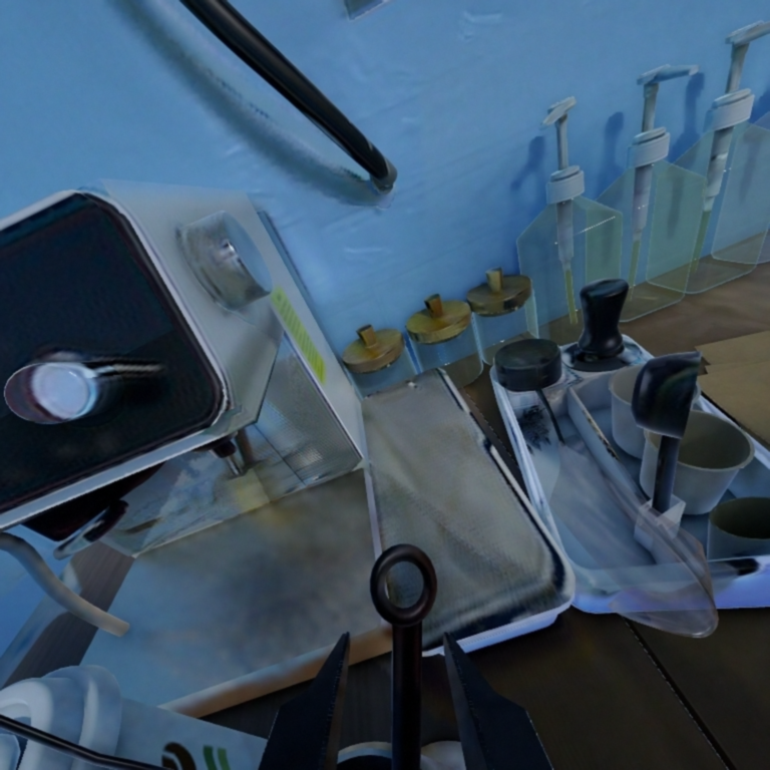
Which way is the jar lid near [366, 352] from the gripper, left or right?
Left.
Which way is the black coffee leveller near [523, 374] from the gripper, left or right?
Right.
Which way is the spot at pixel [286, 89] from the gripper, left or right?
Left.
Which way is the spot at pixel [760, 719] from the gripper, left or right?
Right.
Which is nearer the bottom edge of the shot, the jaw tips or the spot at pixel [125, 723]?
The spot at pixel [125, 723].
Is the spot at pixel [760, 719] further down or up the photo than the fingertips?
Down.
